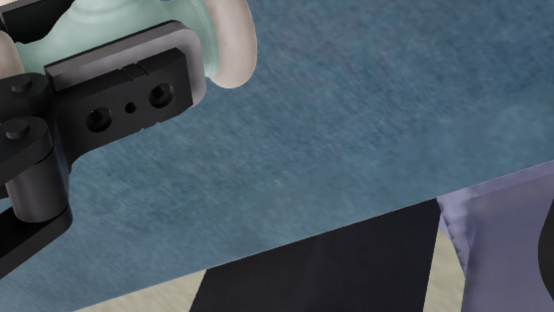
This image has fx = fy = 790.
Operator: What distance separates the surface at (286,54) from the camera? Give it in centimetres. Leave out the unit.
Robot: 42.5
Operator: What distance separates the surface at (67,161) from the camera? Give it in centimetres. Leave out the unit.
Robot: 17.3
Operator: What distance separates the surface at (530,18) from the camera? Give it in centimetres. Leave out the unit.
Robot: 37.4
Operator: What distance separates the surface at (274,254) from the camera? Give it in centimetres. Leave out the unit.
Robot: 70.5
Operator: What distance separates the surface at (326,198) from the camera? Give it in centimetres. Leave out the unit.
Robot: 49.6
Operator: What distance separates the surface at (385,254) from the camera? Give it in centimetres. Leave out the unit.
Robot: 74.4
